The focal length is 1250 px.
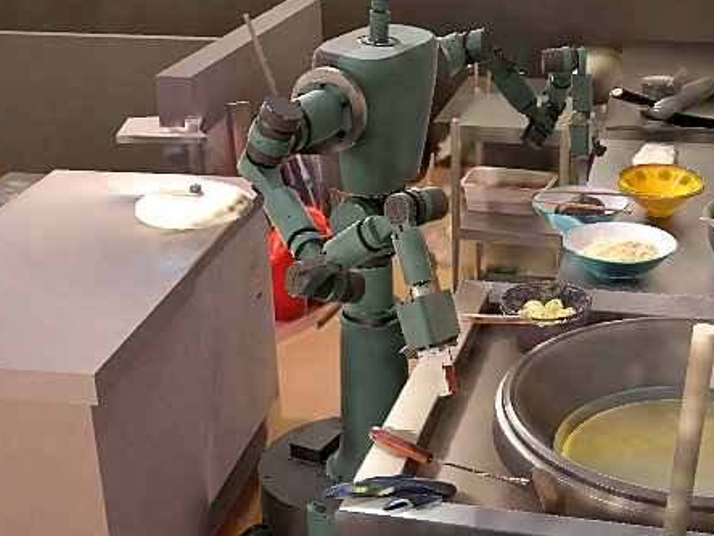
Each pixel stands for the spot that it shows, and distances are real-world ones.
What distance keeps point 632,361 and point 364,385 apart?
701mm

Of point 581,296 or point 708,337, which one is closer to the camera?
point 708,337

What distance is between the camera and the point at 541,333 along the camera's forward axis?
2.374 meters

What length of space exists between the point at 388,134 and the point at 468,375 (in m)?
0.543

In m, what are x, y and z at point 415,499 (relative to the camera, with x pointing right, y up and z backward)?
(0.086, -0.341, -1.830)

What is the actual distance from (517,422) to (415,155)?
2.766ft

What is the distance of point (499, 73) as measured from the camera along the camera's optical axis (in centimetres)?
296.3

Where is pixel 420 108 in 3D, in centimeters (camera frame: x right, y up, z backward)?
(13.5, 33.6, -265.6)

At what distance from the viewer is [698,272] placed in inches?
105.67

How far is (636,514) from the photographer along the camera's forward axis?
5.950ft

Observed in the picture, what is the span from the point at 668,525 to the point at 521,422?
0.451m

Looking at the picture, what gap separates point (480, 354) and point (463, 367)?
0.203 ft

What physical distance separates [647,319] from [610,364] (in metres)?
0.119

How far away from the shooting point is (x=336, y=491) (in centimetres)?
183.7

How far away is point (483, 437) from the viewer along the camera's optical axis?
213.1 centimetres

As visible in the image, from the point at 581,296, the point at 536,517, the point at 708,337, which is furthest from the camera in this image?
the point at 581,296

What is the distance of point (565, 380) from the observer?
2295mm

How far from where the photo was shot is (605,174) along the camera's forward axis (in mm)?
3349

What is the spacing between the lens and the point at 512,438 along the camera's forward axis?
2017mm

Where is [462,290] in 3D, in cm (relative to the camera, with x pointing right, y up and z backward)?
(21.7, -4.6, -256.1)

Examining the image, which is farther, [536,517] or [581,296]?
[581,296]

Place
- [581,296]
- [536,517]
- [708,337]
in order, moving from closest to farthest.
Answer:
[708,337], [536,517], [581,296]
